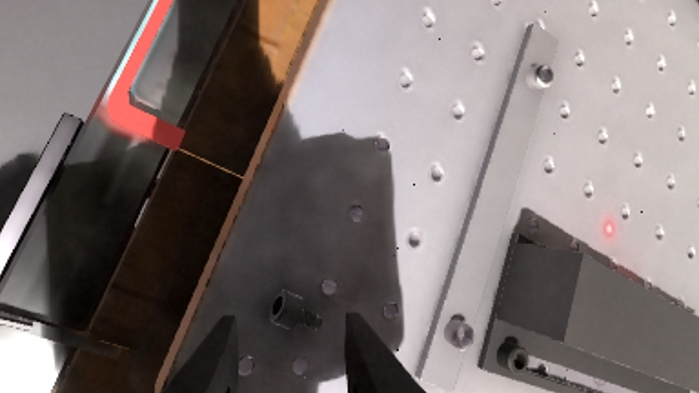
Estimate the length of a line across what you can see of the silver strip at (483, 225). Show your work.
Real size ≈ 14.1 cm
Edge pixels: (433, 385), (545, 31)
Size in pixels = √((545 − 433)² + (385 − 31)²) = 371 px
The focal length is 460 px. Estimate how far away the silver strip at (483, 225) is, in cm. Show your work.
Depth = focal length × real size / size in pixels = 460 × 14.1 / 371 = 17.5 cm
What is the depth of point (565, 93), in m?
0.194
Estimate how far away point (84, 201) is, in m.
0.138
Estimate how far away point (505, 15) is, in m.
0.184
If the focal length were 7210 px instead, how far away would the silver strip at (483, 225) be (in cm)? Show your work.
Depth = focal length × real size / size in pixels = 7210 × 14.1 / 371 = 274.0 cm
